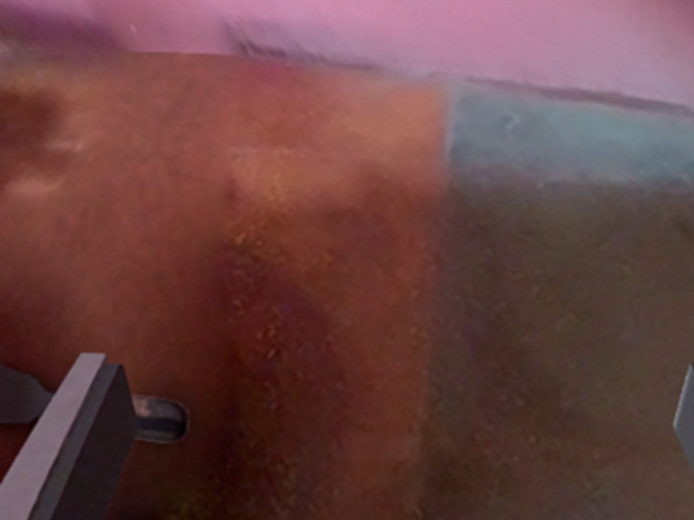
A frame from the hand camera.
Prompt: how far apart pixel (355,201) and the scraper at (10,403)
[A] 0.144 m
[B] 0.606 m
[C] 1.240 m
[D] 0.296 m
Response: D

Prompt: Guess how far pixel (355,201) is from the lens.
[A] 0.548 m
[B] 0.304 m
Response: A

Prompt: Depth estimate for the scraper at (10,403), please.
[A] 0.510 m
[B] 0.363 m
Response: A

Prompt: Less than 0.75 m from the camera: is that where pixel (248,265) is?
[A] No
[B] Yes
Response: B

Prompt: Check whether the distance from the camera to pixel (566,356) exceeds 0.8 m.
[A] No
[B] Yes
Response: A

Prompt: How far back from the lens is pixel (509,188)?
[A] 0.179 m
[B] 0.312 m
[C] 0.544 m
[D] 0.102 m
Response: C

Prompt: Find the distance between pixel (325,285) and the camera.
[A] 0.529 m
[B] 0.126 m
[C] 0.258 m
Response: A

